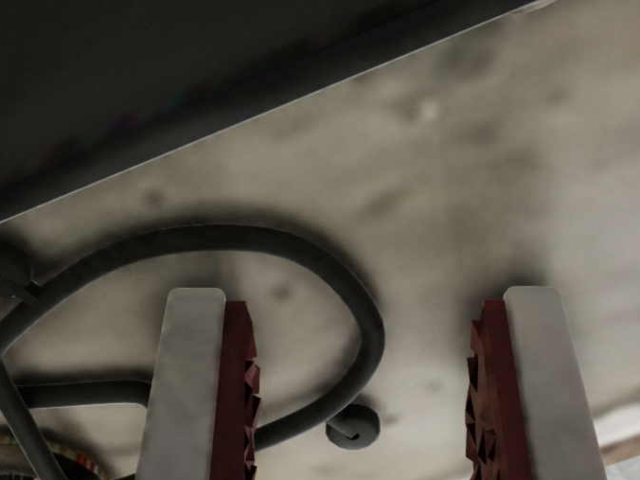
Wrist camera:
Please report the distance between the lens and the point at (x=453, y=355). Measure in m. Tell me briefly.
The point at (x=453, y=355) appears at a camera distance of 0.122 meters.
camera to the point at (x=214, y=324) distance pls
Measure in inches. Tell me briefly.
From where the picture was taken, the point at (x=214, y=324) is about 4.2 inches away.
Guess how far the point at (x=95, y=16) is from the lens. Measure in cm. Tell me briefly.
From the viewpoint of this photo, the point at (x=95, y=16) is 6.6 centimeters away.
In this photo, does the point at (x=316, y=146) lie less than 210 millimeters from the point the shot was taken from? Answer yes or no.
Yes
